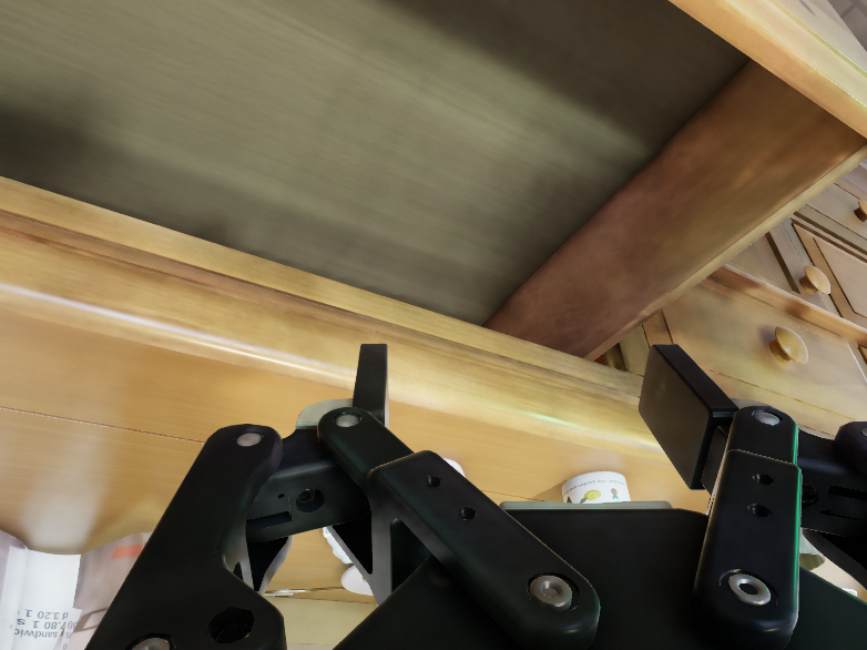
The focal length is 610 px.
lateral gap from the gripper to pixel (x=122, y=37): left by 0.208 meters
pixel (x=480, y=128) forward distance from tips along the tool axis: 0.340 meters
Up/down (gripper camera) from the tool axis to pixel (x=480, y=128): up
